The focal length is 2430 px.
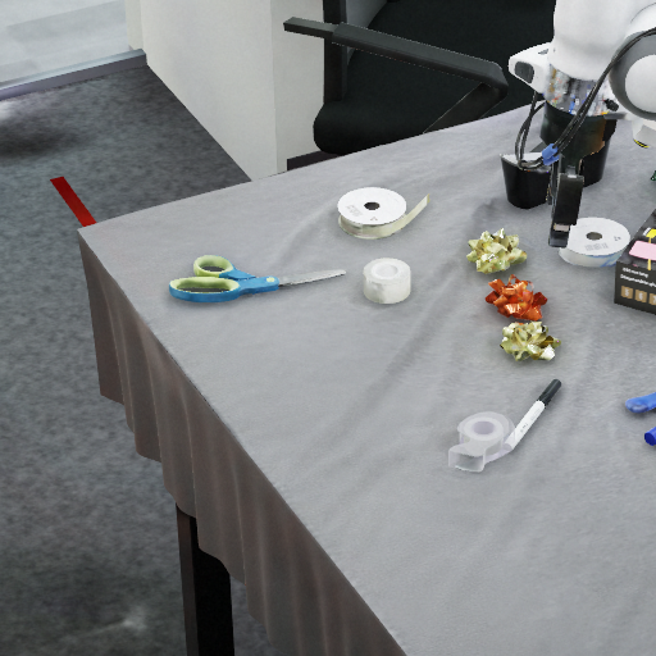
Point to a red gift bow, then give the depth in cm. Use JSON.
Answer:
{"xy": [523, 306], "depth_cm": 271.1}

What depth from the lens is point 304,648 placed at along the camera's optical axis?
257.5cm

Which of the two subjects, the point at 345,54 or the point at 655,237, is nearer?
the point at 655,237

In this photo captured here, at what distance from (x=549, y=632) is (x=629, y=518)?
0.193 meters

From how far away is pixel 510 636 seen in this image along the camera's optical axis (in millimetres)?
2291

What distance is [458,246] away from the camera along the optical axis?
9.349 ft

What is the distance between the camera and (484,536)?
2.411m

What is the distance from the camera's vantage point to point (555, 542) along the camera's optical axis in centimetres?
240.2

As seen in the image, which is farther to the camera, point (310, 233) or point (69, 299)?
point (69, 299)

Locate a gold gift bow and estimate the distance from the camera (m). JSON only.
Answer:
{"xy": [492, 250], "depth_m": 2.796}

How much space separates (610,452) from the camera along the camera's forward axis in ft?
8.266

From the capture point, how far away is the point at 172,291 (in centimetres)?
276.9

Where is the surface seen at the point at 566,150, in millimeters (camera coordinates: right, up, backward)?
(268, 199, -2725)

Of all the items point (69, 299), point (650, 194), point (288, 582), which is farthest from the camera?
point (69, 299)

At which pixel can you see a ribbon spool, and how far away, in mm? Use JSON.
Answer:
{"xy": [365, 204], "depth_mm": 2905}

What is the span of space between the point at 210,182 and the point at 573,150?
173.6 cm

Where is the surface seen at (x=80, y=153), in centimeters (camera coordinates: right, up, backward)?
(-45.8, 32.3, -448.6)

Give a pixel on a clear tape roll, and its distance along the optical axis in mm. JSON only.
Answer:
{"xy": [495, 427], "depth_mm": 2523}

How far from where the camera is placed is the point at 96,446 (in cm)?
374.4

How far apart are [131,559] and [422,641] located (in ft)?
4.225

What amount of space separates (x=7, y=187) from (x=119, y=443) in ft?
2.676
